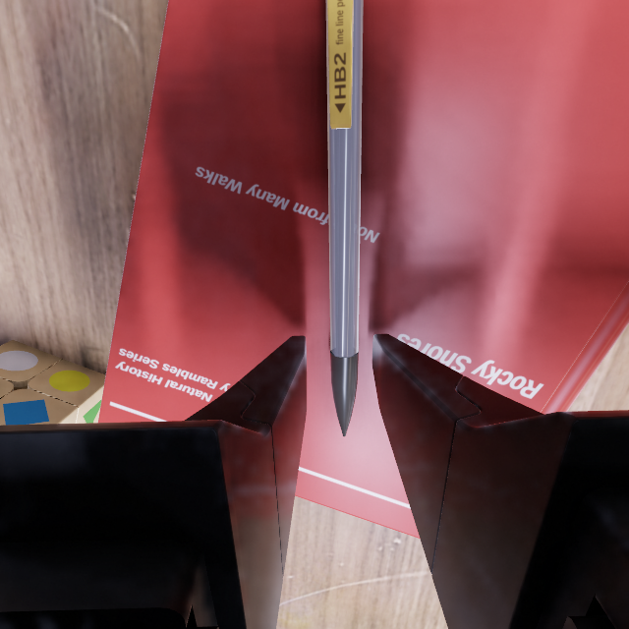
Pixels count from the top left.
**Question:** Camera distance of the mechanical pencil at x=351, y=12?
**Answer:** Maybe 8.3 cm.

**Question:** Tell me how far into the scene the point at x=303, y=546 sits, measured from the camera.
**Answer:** I'd say 20.6 cm.

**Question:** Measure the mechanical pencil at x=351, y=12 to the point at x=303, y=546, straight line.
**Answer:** 22.6 cm

